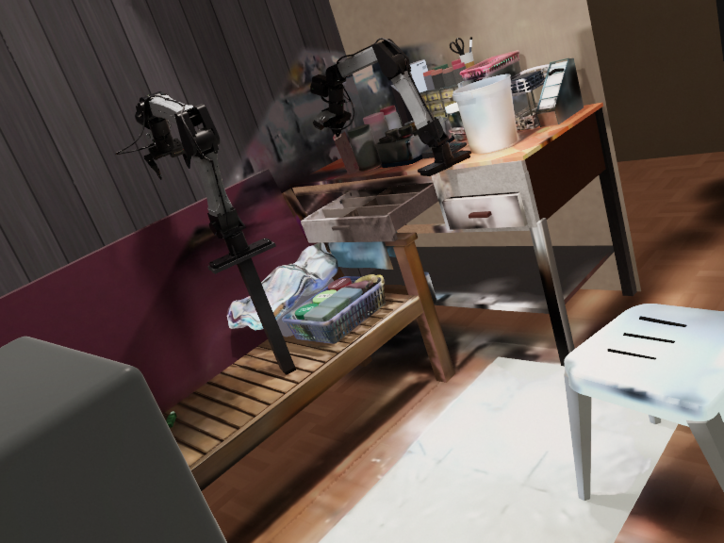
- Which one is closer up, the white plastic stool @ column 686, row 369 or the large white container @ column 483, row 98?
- The white plastic stool.
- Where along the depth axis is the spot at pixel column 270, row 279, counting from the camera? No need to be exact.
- The camera is 2.4 m from the spot at pixel column 270, row 279.
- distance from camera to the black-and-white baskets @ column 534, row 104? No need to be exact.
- 2.6 m or so.
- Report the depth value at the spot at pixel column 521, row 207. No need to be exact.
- Around 2.2 m.
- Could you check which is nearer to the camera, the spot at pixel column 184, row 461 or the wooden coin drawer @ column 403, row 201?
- The spot at pixel column 184, row 461, by the look of it.
